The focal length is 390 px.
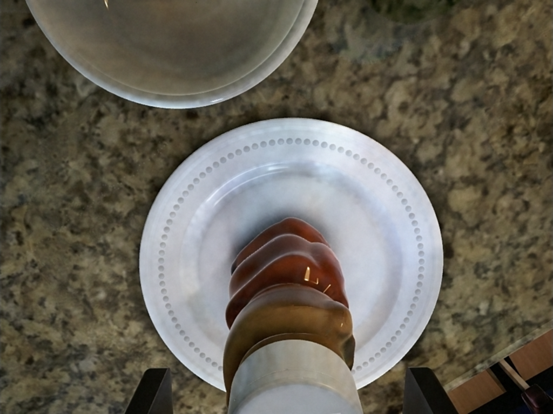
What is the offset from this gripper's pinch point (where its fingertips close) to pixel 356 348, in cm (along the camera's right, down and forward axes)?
(4.9, 3.6, 12.6)

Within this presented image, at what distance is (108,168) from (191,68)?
8.3 centimetres

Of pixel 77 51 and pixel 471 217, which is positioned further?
pixel 471 217

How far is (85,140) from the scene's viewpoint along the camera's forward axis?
0.235 m

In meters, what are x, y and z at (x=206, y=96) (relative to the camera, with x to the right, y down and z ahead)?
(-0.031, -0.049, 0.169)

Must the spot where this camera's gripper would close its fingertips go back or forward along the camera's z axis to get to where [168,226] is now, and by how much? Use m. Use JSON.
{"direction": "forward", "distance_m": 0.107}

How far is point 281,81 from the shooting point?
229 millimetres

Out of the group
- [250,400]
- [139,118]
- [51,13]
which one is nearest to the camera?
[250,400]

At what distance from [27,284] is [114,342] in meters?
0.068

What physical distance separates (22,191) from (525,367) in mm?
1517

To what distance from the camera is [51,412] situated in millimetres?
273

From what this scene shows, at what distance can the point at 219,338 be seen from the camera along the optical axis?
0.832 ft

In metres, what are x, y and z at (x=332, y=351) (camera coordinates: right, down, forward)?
(0.018, 0.046, 0.124)

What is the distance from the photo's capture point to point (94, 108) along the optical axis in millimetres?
231

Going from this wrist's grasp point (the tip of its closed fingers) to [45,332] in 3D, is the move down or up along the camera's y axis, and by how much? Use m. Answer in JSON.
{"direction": "down", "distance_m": 0.028}

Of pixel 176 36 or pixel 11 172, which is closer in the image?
pixel 176 36

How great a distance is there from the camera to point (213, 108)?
232 mm

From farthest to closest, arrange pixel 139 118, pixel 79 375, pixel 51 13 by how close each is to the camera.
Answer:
1. pixel 79 375
2. pixel 139 118
3. pixel 51 13

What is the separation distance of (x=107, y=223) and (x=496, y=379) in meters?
0.396

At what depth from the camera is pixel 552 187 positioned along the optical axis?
0.802 ft

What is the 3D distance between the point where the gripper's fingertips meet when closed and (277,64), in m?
0.126

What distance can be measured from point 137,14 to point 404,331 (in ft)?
0.810

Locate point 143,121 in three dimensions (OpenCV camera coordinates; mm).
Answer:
(-80, -52, 233)

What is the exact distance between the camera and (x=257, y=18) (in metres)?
0.205

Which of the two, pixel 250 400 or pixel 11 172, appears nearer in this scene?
pixel 250 400

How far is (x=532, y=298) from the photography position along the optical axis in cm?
26.0

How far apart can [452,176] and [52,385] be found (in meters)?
0.304
